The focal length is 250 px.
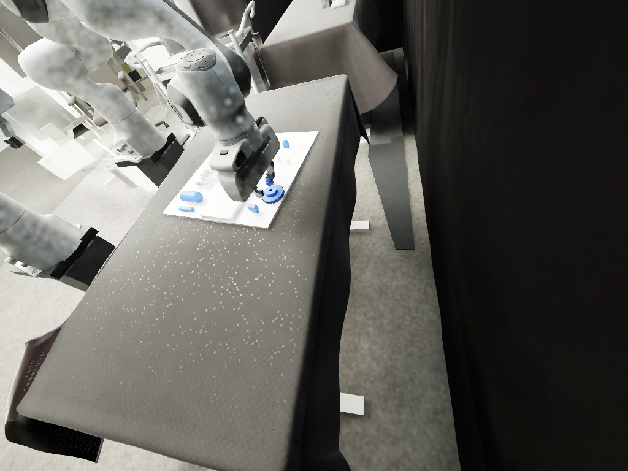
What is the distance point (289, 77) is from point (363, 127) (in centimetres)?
87.4

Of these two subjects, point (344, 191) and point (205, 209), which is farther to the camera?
point (344, 191)

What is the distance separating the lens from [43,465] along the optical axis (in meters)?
1.211

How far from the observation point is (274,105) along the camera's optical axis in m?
0.999

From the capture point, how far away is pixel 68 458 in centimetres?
120.0

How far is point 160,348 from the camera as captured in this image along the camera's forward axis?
0.499m

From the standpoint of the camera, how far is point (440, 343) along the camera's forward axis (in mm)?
1068

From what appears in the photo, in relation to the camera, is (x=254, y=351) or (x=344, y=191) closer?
(x=254, y=351)

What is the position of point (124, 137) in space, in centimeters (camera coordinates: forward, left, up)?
(93.0, 70.0, 36.4)

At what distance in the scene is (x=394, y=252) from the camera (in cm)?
137.6

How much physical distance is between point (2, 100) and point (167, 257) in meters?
0.389

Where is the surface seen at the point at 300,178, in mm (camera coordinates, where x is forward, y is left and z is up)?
(690, 38, 156)

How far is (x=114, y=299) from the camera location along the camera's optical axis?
2.002 ft

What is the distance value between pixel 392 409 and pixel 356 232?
0.880 m

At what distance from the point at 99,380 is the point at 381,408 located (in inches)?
37.03

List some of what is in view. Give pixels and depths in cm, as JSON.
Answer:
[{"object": "large blue gear", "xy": [276, 192], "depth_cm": 65.1}, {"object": "dark grey strip", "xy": [385, 115], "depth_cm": 213.1}]

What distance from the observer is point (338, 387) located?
60.9 cm

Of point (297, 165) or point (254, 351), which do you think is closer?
point (254, 351)
